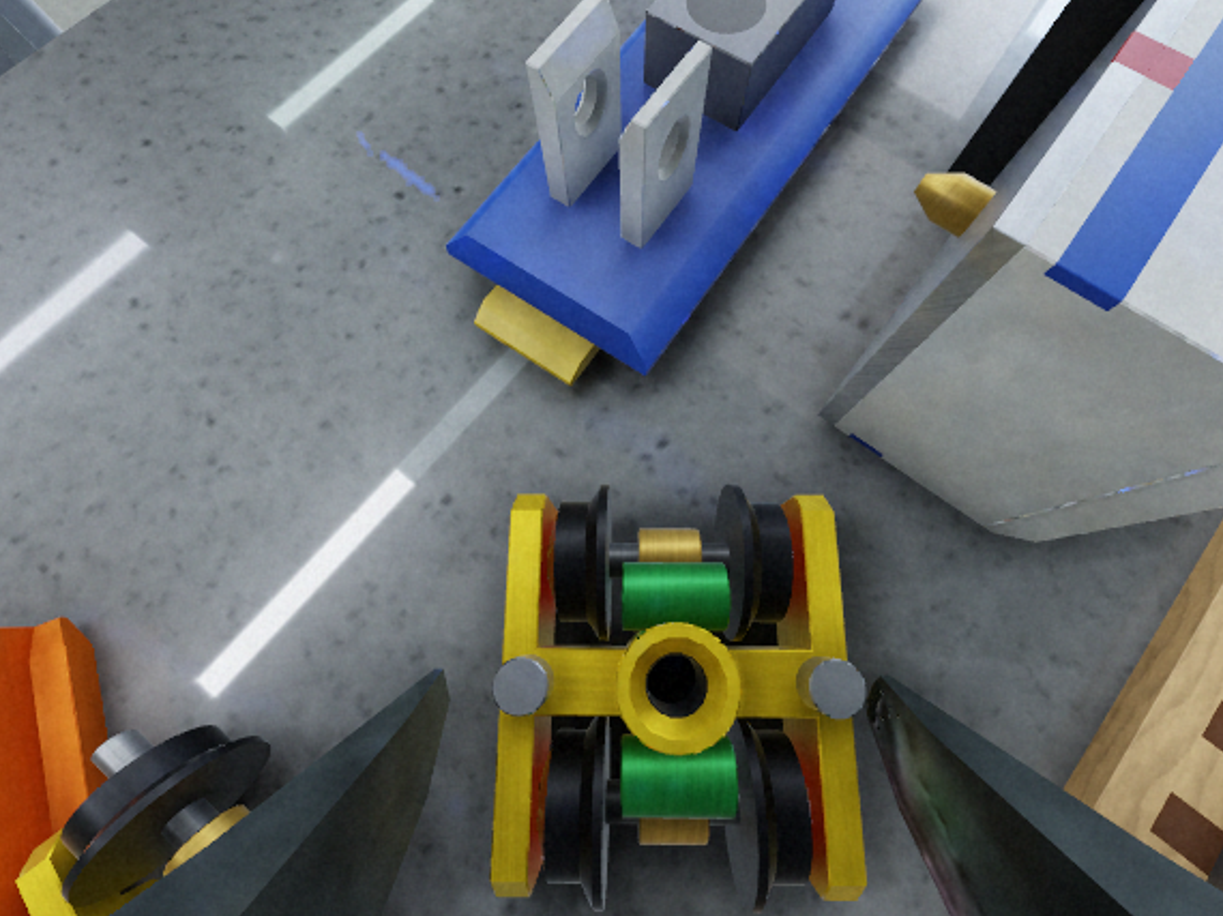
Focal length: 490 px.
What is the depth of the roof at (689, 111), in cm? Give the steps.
True size ≈ 6.2 cm
Edge pixels: (564, 20), (787, 183)
Size in pixels = √((787 - 564)² + (183 - 20)²) = 276 px
Distance = focal length · true size / size in pixels = 490 · 6.2 / 276 = 11.0 cm
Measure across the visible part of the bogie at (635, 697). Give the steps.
True size ≈ 5.8 cm
Edge pixels: (493, 696), (864, 700)
Size in pixels = √((864 - 493)² + (700 - 696)²) = 371 px
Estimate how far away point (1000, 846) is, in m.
0.06
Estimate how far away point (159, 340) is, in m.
0.13
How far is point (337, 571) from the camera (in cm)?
11.5
